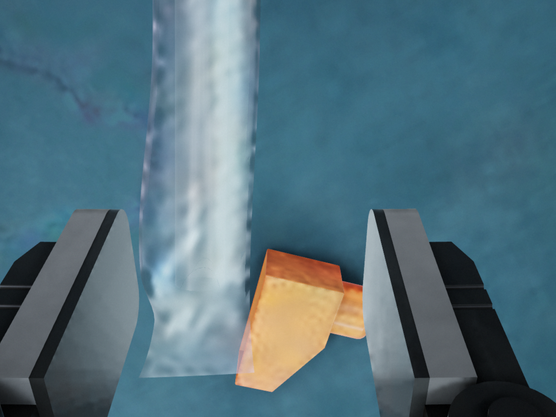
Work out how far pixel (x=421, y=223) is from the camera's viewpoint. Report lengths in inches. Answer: Roughly 3.7 in.
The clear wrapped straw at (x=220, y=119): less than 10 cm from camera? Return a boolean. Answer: False
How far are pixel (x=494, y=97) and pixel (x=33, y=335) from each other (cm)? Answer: About 27.2 cm.
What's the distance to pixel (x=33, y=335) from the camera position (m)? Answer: 0.074 m from the camera.
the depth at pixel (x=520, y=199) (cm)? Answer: Depth: 32.2 cm.
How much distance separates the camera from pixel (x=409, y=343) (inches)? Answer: Pixel (x=409, y=343) sits about 2.9 in away.
